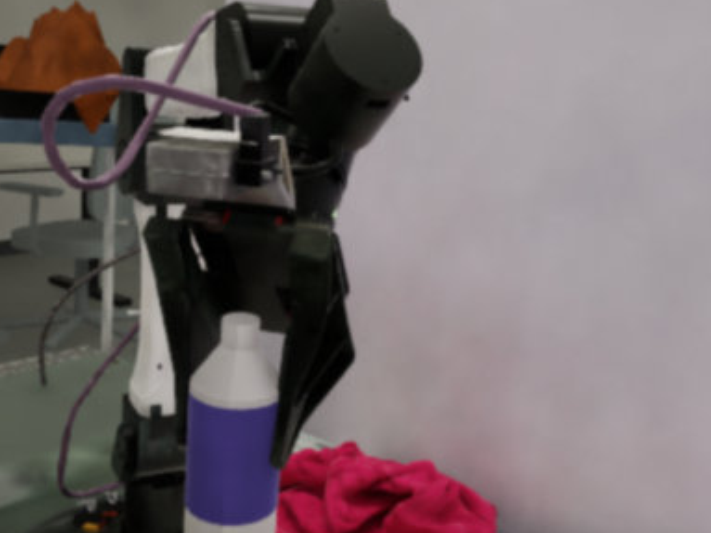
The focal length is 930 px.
Now determine: the surface at (414, 353) or the white bottle near (240, 491), which is farther from the camera? Answer in a sentence. Seen from the camera, of the surface at (414, 353) and the white bottle near (240, 491) the further one is the surface at (414, 353).
What's the range from the camera to the surface at (496, 160)? Answer in a sentence. The camera is separated from the surface at (496, 160) by 97.0 cm.
how about the surface at (513, 201), is it farther than 200 cm from the camera no
Who's farther from the camera here, the surface at (234, 142) or the surface at (212, 322)? Answer in a sentence. Comparing the surface at (212, 322) and the surface at (234, 142), the more distant object is the surface at (212, 322).
